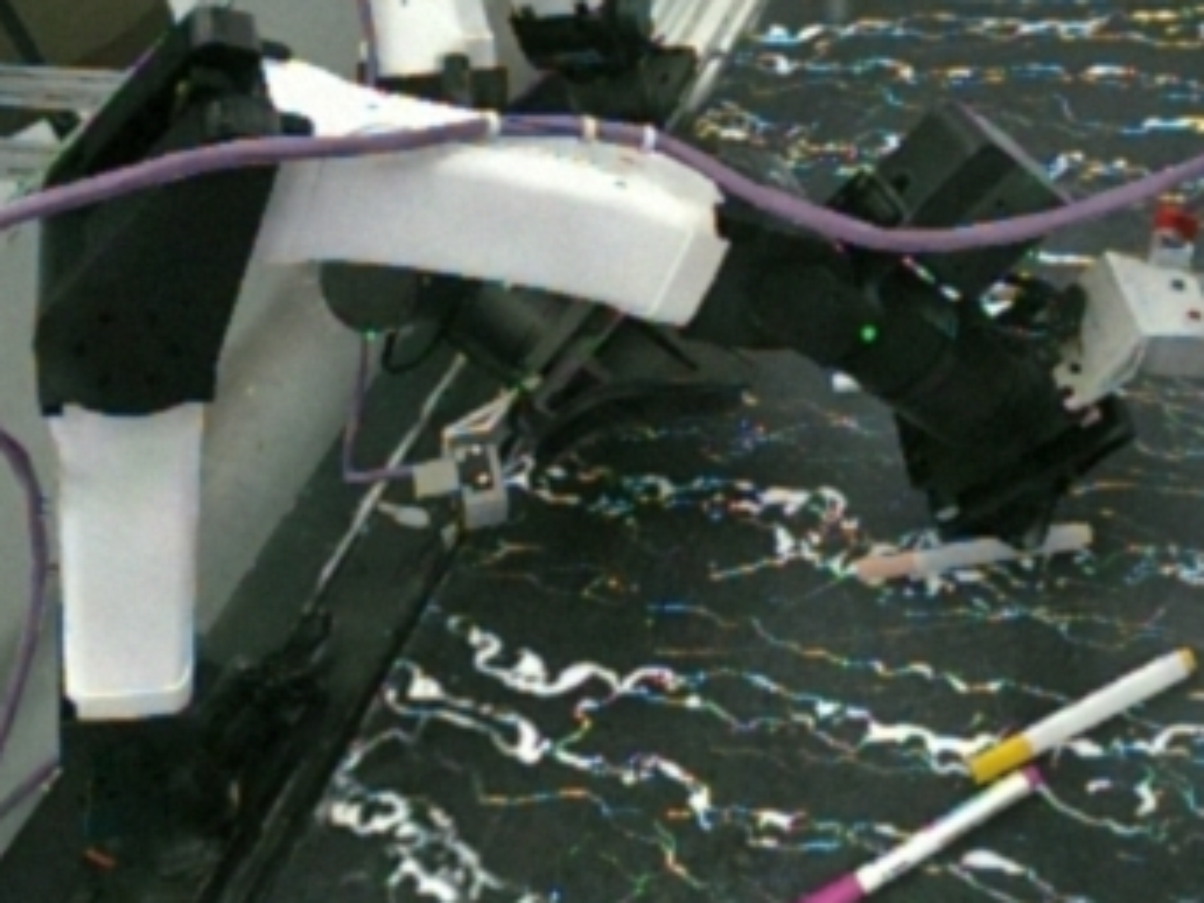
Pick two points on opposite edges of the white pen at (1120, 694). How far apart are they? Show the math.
Physical span ≈ 9.2 cm
Opposite edges: (1029, 742), (1193, 657)
Apparent span = √((1193 − 1029)² + (742 − 657)²) = 185 px
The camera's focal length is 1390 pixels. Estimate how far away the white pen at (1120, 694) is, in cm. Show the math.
Distance from the camera = focal length × physical span ÷ apparent span = 1390 × 9.2 ÷ 185 = 69.1 cm
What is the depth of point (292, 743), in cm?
76.3
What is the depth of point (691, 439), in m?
0.864
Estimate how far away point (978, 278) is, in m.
0.578
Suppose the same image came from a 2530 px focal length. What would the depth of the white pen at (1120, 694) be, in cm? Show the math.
Distance from the camera = focal length × physical span ÷ apparent span = 2530 × 9.2 ÷ 185 = 125.8 cm
